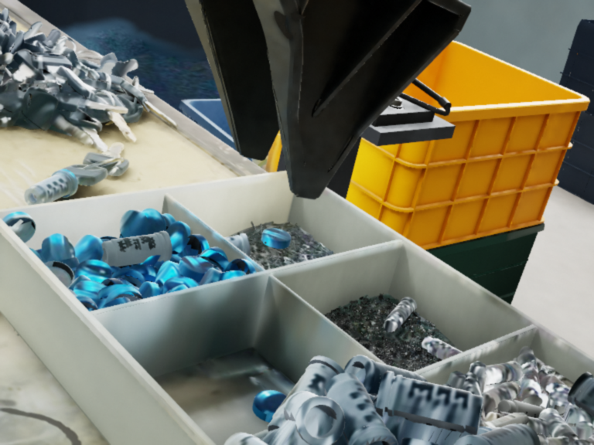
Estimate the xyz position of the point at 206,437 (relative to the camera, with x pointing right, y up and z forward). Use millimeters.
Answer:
(-28, -68, 268)

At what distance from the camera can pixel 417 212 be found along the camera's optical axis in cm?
176.4

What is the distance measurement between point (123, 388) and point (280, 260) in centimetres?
16.9

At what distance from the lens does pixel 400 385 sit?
255 millimetres

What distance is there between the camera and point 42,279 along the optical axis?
1.112ft

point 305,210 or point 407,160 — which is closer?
point 305,210

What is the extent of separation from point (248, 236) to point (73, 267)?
114 mm

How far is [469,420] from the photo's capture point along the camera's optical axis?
248 mm

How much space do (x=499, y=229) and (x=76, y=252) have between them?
5.606 ft

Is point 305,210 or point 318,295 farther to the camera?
point 305,210

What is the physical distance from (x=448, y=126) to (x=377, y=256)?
367 mm

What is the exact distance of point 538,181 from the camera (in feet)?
6.64

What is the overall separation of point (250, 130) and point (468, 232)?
1683mm

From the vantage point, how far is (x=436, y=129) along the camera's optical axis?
0.75m

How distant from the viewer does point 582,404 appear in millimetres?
340

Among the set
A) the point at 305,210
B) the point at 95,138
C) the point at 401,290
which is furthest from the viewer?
the point at 95,138

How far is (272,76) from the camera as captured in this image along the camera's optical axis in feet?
0.82

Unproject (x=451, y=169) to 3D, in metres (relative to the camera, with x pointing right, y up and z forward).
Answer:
(0.320, 0.110, 1.771)

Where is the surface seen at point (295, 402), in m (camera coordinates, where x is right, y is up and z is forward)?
(-0.001, -0.055, 0.261)

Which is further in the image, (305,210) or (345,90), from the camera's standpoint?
(305,210)

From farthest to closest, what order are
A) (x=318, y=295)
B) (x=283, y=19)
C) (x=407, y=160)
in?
(x=407, y=160), (x=318, y=295), (x=283, y=19)

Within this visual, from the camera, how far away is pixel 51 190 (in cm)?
47.0

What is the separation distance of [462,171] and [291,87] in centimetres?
158.3
